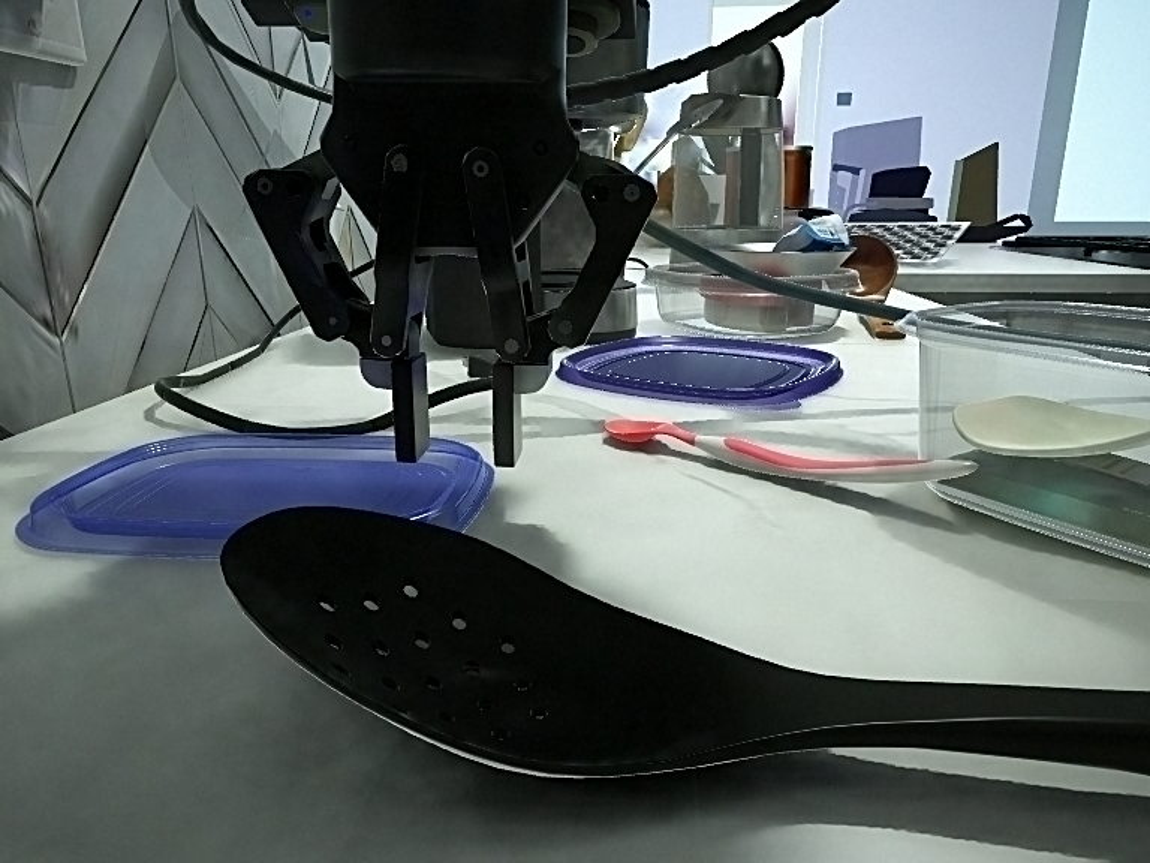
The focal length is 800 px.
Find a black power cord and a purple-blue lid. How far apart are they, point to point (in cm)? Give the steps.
Black power cord: pixel (244, 426), depth ≈ 38.5 cm
Purple-blue lid: pixel (780, 367), depth ≈ 53.0 cm
Difference across the image ≈ 29.9 cm
Depth difference = 53.0 − 38.5 = 14.5 cm
Distance = √(difference across the image² + depth difference²) = √(29.9² + 14.5²) = 33.2 cm
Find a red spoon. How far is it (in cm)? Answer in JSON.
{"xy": [957, 468], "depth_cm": 27.6}
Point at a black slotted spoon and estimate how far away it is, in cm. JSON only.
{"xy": [686, 710], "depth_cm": 16.4}
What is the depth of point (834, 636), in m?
0.208
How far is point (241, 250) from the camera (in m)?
0.605
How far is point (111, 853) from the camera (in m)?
0.139
